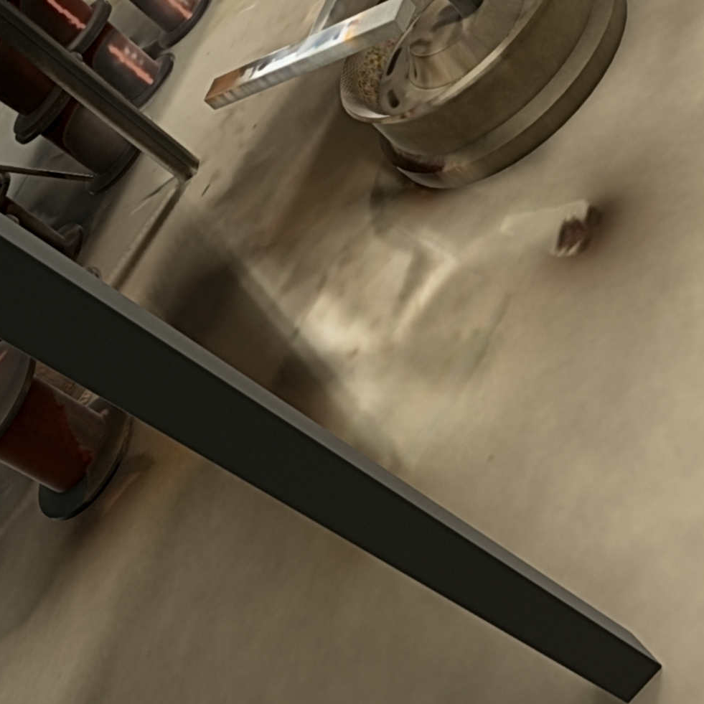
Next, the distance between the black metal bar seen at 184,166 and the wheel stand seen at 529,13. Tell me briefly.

Approximately 1.00 meters.

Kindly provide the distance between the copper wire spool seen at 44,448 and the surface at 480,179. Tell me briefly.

Somewhere around 0.82 meters.

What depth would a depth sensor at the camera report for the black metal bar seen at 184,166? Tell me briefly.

About 2.04 meters.

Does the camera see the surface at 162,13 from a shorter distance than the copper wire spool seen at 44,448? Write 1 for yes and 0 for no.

0

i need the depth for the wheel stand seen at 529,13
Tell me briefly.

Estimated at 1.21 meters.

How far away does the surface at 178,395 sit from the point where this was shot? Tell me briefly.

0.53 meters or so.

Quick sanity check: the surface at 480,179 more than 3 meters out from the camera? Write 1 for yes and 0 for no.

0

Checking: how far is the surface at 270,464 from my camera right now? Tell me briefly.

Roughly 0.58 meters.

